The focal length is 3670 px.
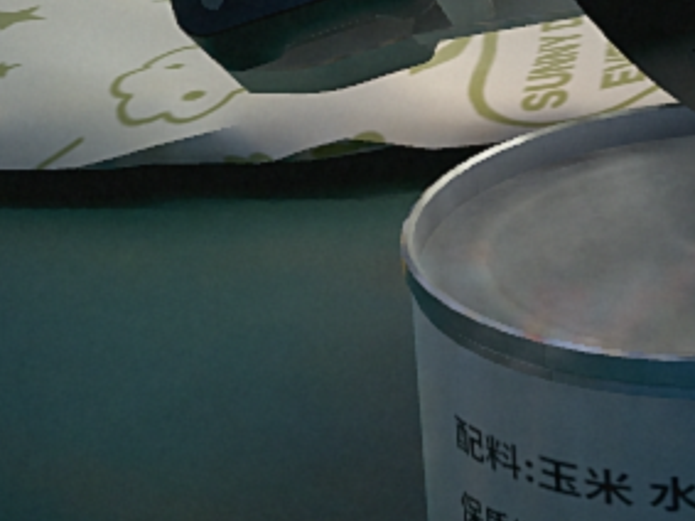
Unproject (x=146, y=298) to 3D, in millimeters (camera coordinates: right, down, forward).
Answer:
(-30, 6, 547)

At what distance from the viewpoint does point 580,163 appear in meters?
0.427

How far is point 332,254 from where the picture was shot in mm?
558

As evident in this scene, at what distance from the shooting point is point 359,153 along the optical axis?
0.595 metres

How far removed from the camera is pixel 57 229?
1.886ft

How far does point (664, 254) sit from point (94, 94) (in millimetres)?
201

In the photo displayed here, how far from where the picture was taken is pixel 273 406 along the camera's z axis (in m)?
0.509

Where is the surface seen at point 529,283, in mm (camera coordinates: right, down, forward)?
(20, 3, 397)

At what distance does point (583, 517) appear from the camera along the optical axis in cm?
38.0

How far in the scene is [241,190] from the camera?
0.584 metres

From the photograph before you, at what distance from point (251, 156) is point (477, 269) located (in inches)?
7.20

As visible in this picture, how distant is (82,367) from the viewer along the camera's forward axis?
526 millimetres

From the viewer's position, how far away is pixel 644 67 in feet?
1.252

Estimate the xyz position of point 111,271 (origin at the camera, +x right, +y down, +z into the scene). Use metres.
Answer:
(-0.036, 0.002, 0.558)

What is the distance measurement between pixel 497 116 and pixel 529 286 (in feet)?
0.610
